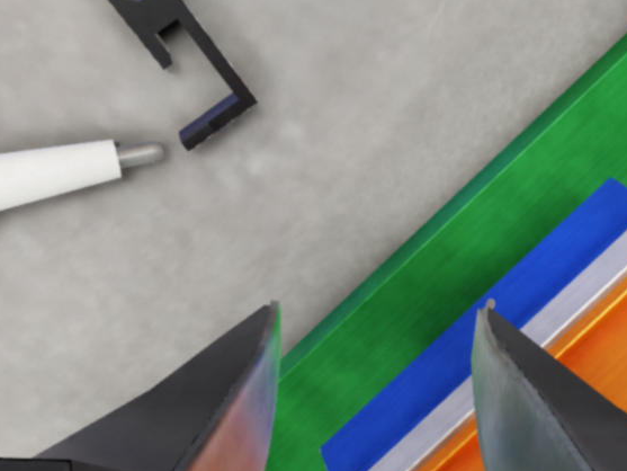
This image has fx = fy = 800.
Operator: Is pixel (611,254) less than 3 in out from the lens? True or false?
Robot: False.
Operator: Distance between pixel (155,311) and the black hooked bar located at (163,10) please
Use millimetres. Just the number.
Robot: 97
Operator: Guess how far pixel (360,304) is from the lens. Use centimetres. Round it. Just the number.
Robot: 27
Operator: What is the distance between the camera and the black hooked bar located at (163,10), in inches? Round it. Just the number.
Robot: 8
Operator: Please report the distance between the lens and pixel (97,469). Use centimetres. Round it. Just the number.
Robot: 6
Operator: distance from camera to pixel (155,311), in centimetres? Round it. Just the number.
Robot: 26
